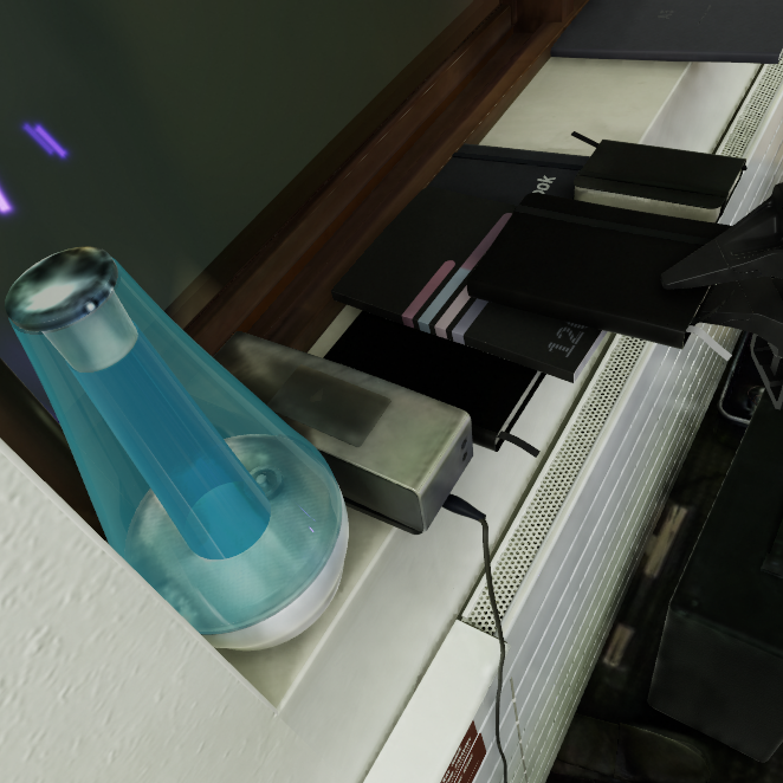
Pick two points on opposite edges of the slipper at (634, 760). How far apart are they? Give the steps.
Physical size ≈ 9.6 cm
Endpoints: (628, 782), (644, 730)
Size in the image = √((644 - 628)² + (782 - 730)²) = 54 px
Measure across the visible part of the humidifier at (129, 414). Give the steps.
Physical size ≈ 17.8 cm
Endpoints: (7, 295), (306, 588)
Size in the image = √((306 - 7)² + (588 - 295)²) = 419 px
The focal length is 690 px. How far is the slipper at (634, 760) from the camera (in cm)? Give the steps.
Depth = focal length × physical size / size in the image = 690 × 9.6 / 54 = 122.7 cm
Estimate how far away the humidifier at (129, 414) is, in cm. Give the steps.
Depth = focal length × physical size / size in the image = 690 × 17.8 / 419 = 29.3 cm
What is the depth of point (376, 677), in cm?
46.6
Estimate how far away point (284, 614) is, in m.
0.34
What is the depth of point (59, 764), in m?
0.24
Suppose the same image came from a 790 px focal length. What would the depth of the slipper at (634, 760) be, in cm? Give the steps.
Depth = focal length × physical size / size in the image = 790 × 9.6 / 54 = 140.4 cm
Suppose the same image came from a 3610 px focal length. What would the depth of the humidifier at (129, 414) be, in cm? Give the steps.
Depth = focal length × physical size / size in the image = 3610 × 17.8 / 419 = 153.4 cm
